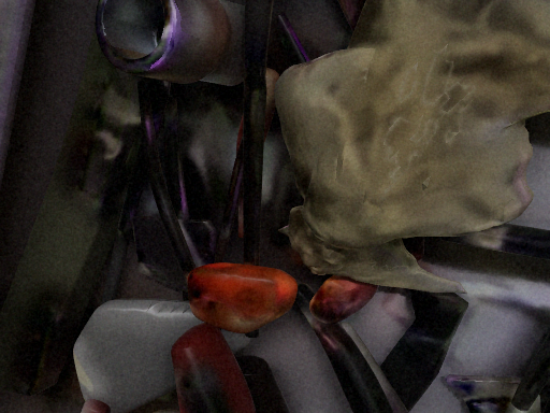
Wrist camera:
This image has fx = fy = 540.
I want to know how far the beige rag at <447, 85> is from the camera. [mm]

About 104 millimetres from the camera.

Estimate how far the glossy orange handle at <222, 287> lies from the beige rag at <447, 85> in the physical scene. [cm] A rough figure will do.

7 centimetres or so.

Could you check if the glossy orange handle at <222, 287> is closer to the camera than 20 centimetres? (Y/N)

Y.

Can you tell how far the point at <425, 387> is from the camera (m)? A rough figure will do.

Maybe 0.16 metres.

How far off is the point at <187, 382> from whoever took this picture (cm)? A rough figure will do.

Roughly 13 centimetres from the viewpoint.

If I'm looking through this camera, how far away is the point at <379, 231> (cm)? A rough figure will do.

Its depth is about 11 centimetres.

